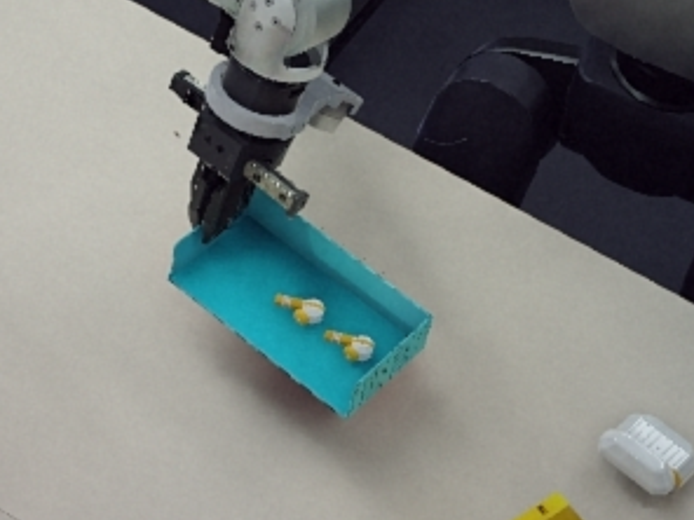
### How far is the turquoise tray at <261, 254> from where the picture was taken?
Options: 0.37 m | 1.43 m | 0.19 m | 0.73 m
1.43 m

### what is distance of the open white earbud case at <650, 462> to the camera
Options: 0.96 m | 1.41 m
1.41 m

### How far is the point at <622, 111> from where the picture was taken?
Options: 0.83 m | 1.70 m
1.70 m

### How far does the point at <123, 464> lie from the point of view of this shot?
Options: 1.40 m | 2.10 m | 0.94 m
1.40 m

### How far would I have to move to get from the open white earbud case at <650, 462> to the turquoise tray at <261, 254> in a straight line?
Options: 0.14 m | 0.27 m
0.27 m

